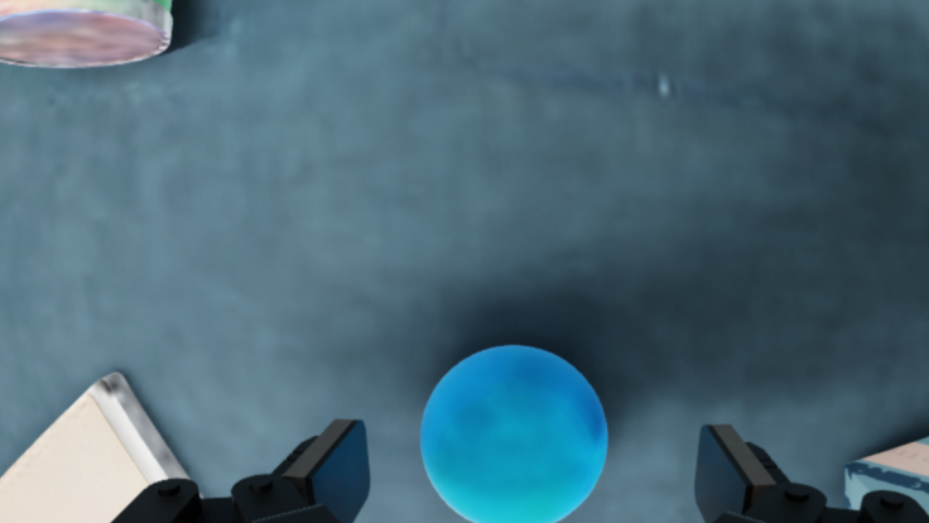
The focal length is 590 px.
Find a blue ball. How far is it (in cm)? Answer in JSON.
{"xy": [491, 451], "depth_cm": 13.4}
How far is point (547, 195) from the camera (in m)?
0.171
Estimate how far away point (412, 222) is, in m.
0.173
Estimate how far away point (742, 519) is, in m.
0.084
